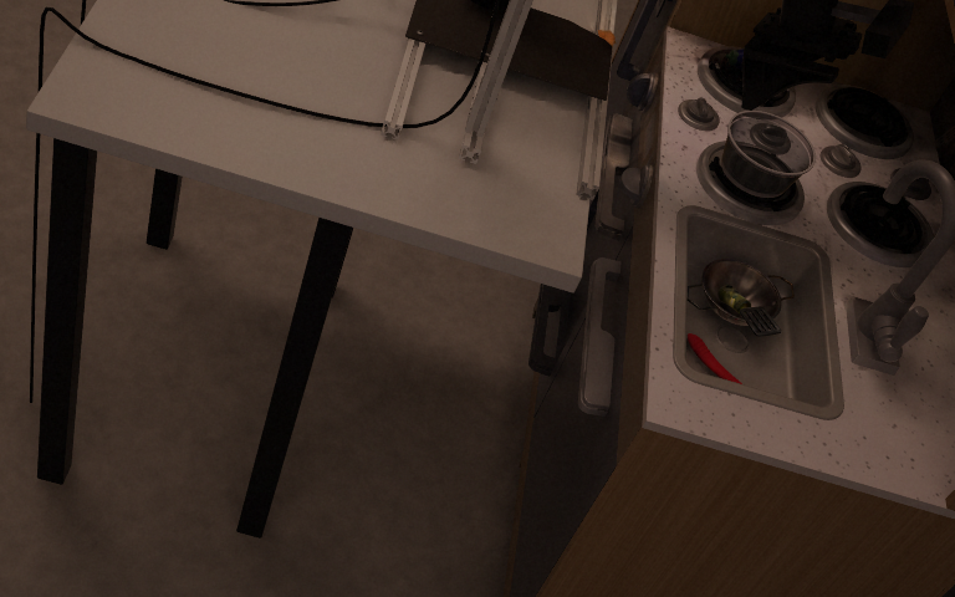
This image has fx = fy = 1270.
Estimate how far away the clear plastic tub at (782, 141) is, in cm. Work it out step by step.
Physical span ≈ 9.3 cm
Opposite edges: (727, 136), (801, 174)
Apparent span = √((801 − 727)² + (174 − 136)²) = 83 px
Distance = focal length × physical span / apparent span = 1270 × 9.3 / 83 = 142.3 cm
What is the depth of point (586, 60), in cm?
147.1
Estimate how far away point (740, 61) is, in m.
1.613
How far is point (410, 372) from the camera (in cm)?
197.0
